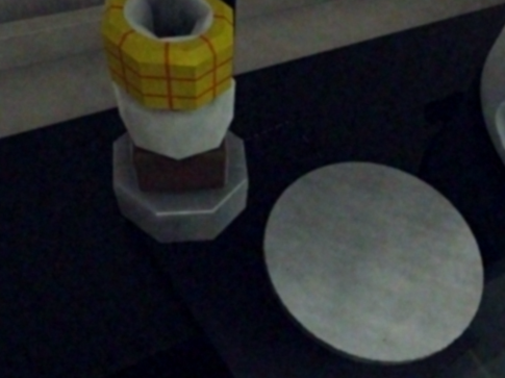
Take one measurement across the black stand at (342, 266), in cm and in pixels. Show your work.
True size: about 15.6 cm
Endpoints: (212, 351), (446, 199)
Apparent size = sqrt((446 - 212)^2 + (351 - 199)^2) = 279 px
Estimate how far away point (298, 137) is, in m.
0.372
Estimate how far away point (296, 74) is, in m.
0.419
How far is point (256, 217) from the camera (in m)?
0.331
